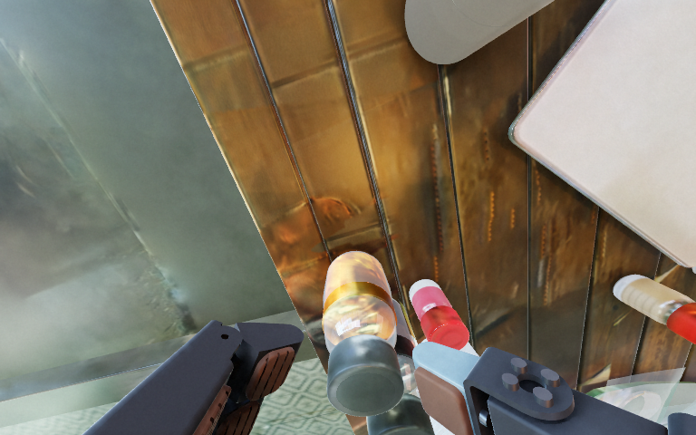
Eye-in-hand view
depth at the orange syrup bottle seen at <358, 275>: 13.1 centimetres
the red capped pink bottle seen at <421, 294> z-depth: 16.0 centimetres
depth of the red capped brown bottle seen at <661, 301>: 15.5 centimetres
the red capped pink bottle seen at <421, 294> to the red capped brown bottle seen at <661, 301> dist: 16.9 centimetres
line length the spot at <659, 154> to the orange syrup bottle seen at <358, 275>: 19.2 centimetres
extra depth of the spot at <536, 111> over the spot at <281, 329>: 3.0 centimetres
deeper of the spot at <659, 154> and the spot at <249, 381>: the spot at <659, 154>
dist the spot at <497, 367> to the spot at <633, 63>: 16.7 centimetres
